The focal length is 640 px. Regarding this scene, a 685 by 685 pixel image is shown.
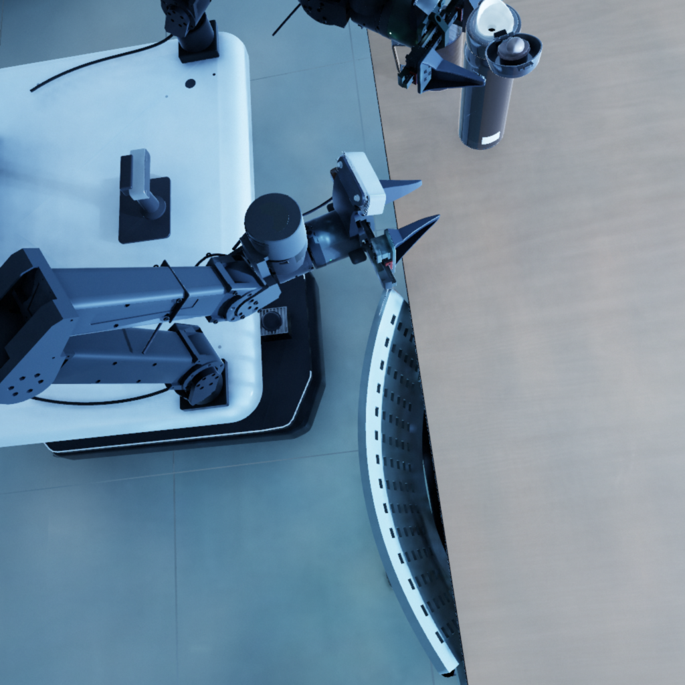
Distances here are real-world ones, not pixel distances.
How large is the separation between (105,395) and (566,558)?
0.669m

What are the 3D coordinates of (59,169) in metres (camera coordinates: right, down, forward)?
(-0.476, -0.290, 1.073)

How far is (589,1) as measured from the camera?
1014mm

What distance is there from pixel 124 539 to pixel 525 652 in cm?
117.4

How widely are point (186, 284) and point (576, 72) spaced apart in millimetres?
705

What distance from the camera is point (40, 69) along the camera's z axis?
1.146 metres

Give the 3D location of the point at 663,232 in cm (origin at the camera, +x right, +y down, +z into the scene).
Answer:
(44.5, -15.2, 88.5)

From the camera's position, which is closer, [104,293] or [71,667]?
[104,293]

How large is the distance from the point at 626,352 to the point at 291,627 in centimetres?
106.1

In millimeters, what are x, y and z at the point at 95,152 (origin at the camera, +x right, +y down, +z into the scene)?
(-415, -320, 1074)

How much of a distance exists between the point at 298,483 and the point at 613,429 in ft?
3.095

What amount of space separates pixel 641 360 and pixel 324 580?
0.983 meters

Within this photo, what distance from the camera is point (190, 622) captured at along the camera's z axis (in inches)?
60.97

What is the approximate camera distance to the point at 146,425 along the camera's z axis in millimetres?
931

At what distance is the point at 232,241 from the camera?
99.0cm

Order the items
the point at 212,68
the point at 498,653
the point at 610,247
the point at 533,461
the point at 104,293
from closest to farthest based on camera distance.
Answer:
the point at 104,293, the point at 498,653, the point at 533,461, the point at 610,247, the point at 212,68

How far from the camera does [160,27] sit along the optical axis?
2.115 m

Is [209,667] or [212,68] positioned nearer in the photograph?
[212,68]

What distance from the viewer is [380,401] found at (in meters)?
0.878

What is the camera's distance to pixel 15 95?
1.134 metres

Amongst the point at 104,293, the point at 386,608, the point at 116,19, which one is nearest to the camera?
the point at 104,293

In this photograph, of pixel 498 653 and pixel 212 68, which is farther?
pixel 212 68

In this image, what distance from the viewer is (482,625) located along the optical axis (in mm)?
775
